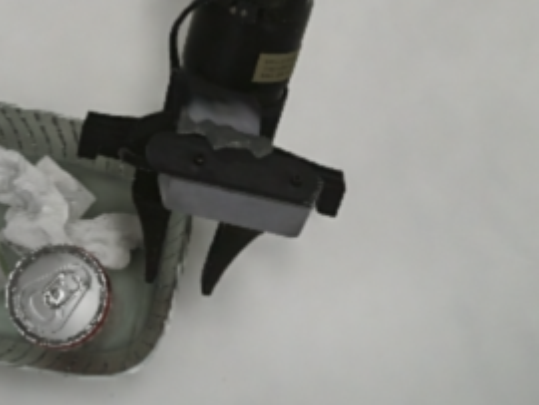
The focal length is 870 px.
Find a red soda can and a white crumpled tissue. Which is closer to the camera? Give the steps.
Red soda can: pixel (44, 288), depth ≈ 46.3 cm
White crumpled tissue: pixel (34, 228), depth ≈ 57.5 cm
Depths: 46.3 < 57.5
Answer: red soda can
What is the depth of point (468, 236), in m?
0.613
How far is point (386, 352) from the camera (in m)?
0.595
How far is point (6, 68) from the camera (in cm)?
64.9
